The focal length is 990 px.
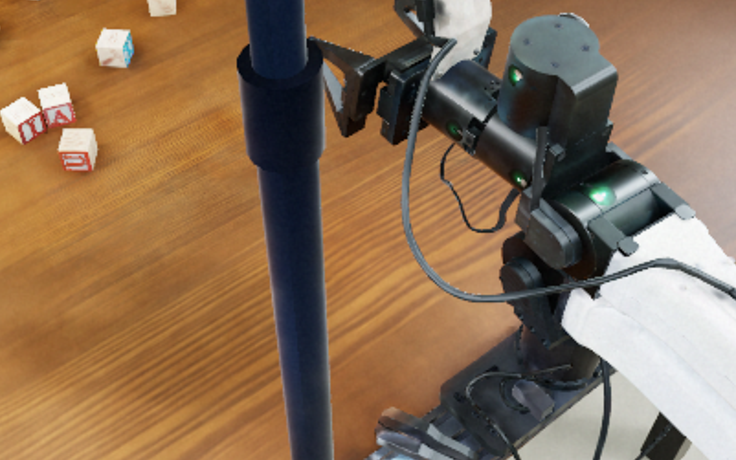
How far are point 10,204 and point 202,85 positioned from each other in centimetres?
24.1

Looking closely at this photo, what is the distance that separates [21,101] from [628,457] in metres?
1.096

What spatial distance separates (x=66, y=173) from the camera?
966 millimetres

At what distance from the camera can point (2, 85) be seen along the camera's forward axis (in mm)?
1043

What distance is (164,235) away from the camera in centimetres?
92.0

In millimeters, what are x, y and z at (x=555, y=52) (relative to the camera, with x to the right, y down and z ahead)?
(117, -112, 631)

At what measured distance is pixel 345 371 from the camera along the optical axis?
836mm

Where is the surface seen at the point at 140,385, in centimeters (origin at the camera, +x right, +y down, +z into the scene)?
(-19.0, 13.0, 82.0)

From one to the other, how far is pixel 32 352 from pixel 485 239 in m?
0.417

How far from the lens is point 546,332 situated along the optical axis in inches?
28.69

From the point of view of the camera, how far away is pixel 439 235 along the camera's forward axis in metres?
0.930

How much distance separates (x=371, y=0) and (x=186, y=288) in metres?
0.444

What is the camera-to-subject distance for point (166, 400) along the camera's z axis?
2.666 ft

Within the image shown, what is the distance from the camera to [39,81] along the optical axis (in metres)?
1.048

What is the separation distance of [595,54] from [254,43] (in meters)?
0.352

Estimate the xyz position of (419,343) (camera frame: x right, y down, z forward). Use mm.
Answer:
(43, 96, 855)

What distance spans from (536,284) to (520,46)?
17.4 centimetres

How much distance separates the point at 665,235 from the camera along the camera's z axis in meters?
0.635
